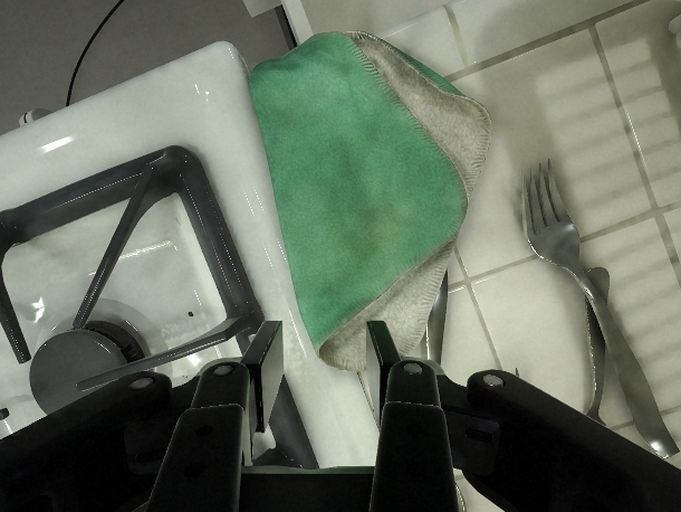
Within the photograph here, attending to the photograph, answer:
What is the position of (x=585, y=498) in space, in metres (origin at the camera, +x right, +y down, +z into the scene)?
(0.046, 0.045, 0.066)

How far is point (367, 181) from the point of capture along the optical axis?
0.647 feet

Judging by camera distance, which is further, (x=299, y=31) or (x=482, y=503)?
(x=299, y=31)

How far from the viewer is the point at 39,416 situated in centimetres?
26.0

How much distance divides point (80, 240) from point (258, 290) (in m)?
0.13

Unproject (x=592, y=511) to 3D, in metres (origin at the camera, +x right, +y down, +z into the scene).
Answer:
(0.048, 0.049, 0.068)

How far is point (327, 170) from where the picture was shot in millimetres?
198

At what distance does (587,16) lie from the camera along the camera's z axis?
0.20 metres

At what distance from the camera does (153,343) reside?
0.25 metres

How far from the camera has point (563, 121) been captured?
20.1cm

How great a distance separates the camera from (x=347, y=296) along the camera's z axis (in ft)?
0.63

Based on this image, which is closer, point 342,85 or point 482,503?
point 342,85

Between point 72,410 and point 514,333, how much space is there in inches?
8.23

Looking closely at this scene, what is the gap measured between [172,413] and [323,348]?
12.6 cm

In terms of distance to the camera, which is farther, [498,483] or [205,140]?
[205,140]

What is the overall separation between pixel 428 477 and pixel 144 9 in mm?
1494

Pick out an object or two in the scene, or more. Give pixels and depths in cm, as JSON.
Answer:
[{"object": "stove grate", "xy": [170, 162], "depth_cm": 20.1}, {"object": "utensil", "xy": [435, 324], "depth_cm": 20.1}, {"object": "fork", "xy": [652, 428], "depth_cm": 20.5}, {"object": "green towel", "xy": [420, 152], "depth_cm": 19.5}]

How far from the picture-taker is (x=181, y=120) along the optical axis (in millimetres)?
217
